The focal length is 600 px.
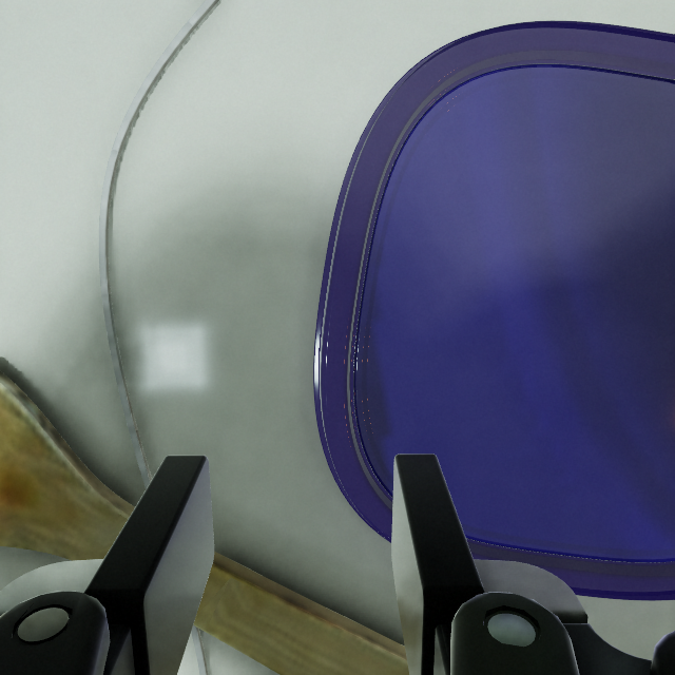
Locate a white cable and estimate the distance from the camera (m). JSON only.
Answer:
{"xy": [108, 190], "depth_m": 0.178}

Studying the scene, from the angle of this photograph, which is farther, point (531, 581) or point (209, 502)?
point (209, 502)

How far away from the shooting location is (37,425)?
0.179 meters

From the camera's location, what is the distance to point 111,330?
182mm

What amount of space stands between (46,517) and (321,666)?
9.5 centimetres

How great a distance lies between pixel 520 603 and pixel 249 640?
0.474 feet

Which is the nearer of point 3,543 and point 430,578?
point 430,578

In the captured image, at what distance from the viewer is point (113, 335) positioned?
182 mm

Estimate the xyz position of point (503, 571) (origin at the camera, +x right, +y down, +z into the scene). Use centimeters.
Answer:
(2.1, 3.0, 7.6)

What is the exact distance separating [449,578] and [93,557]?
0.147 meters

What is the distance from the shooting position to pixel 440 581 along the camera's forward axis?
70 millimetres

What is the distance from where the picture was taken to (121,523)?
0.594 ft

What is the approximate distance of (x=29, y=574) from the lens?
0.247 ft

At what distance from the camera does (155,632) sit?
0.073 metres

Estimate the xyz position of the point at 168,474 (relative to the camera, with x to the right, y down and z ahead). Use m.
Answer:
(-0.027, 0.022, 0.095)

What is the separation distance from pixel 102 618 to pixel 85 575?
0.60 inches

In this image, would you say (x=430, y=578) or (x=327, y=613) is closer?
(x=430, y=578)

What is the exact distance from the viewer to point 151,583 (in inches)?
2.81
